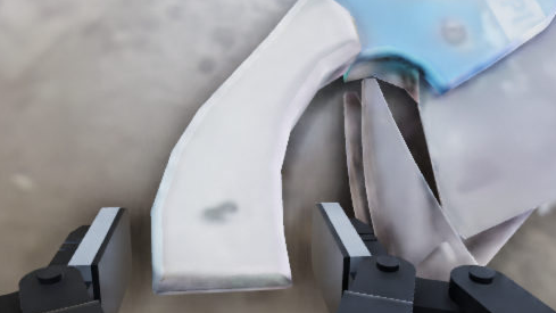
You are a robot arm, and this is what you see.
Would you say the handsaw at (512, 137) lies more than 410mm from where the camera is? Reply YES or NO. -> NO.
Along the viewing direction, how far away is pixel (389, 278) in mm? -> About 111mm.
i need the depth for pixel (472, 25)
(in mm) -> About 171mm.
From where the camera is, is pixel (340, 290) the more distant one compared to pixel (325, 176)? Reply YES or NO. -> NO.
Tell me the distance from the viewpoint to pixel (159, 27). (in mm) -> About 171mm.
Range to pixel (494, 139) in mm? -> About 162mm.
